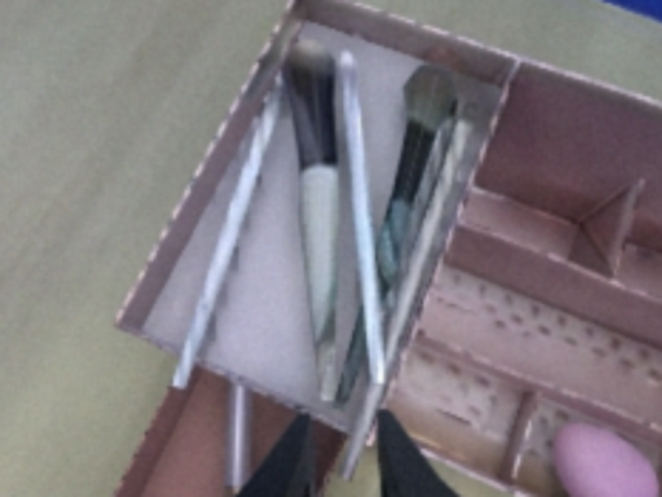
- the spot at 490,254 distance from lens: 23 cm.
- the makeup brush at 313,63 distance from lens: 19 cm.
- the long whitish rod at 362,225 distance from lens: 17 cm.
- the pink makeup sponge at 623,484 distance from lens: 21 cm.
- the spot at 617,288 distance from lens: 21 cm.
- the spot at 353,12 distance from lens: 20 cm.
